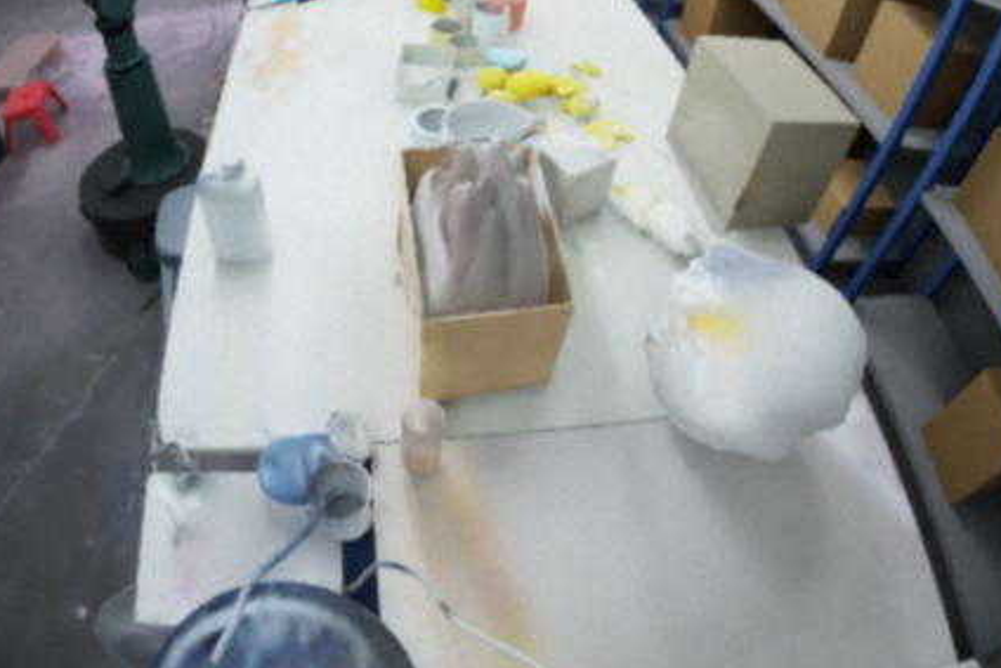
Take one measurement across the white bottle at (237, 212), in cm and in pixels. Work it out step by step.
True size ≈ 10.7 cm
Opposite edges: (205, 219), (266, 207)
Size in the image = √((266 − 205)² + (219 − 207)²) = 62 px
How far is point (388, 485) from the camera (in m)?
0.90
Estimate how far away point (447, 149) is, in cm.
103.0
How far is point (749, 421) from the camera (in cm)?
74.4
